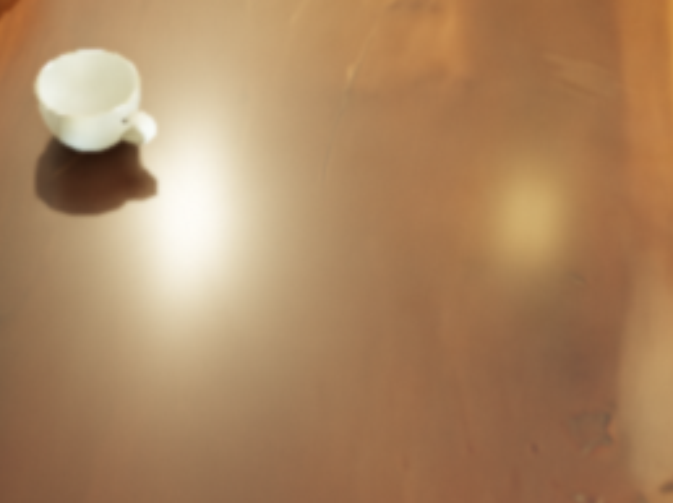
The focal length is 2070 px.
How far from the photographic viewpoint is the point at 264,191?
2037 millimetres

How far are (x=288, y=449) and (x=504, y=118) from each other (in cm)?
48.8

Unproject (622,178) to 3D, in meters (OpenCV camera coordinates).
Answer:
(0.286, -0.073, 2.065)

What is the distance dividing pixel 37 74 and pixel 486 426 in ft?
2.10

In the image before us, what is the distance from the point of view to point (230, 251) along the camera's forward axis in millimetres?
1978

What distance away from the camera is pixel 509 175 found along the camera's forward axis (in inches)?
81.22

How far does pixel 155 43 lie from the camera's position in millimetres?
2191

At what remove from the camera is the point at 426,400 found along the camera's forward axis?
185.6 cm

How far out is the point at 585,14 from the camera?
2.24 m

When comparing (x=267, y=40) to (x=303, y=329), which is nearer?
(x=303, y=329)

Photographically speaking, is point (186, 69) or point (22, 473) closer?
point (22, 473)

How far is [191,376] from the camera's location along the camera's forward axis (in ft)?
6.13

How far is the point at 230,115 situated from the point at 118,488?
0.48m

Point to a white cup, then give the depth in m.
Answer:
(89, 79), 2.095 m

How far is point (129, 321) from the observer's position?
6.275 feet

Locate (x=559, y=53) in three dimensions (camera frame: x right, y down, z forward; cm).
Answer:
(23.7, -21.1, 219.7)

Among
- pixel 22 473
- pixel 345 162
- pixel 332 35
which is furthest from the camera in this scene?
pixel 332 35

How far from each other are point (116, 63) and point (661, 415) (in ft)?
2.14
